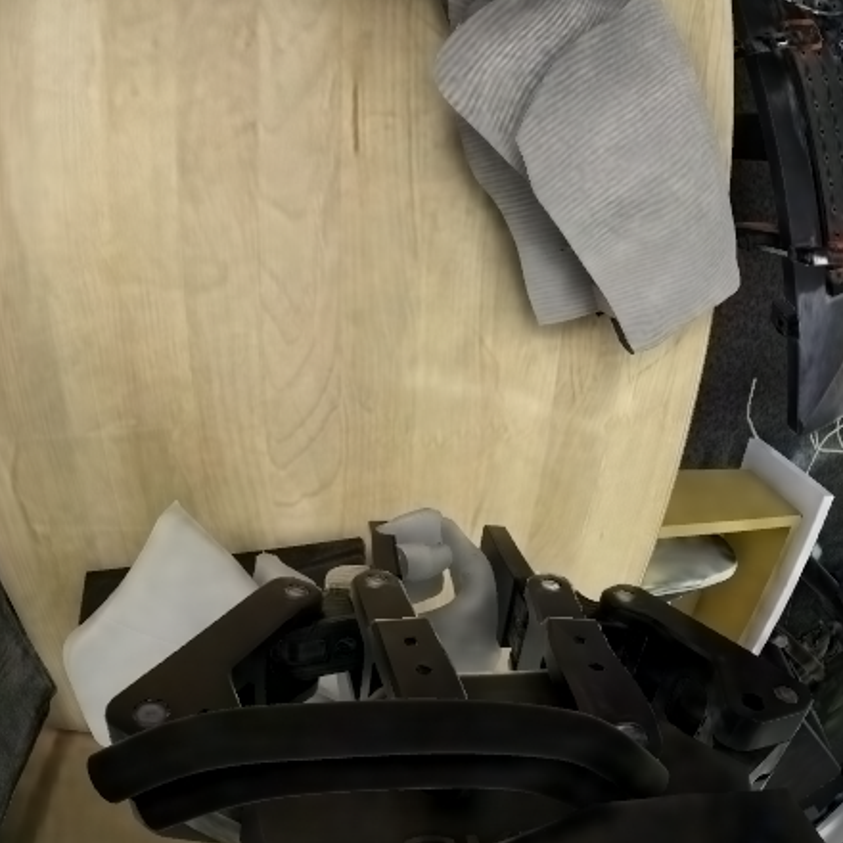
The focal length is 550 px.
The straight-line distance between the gripper tips and the grey folded cloth located at (x=529, y=35) is 22.1 cm.
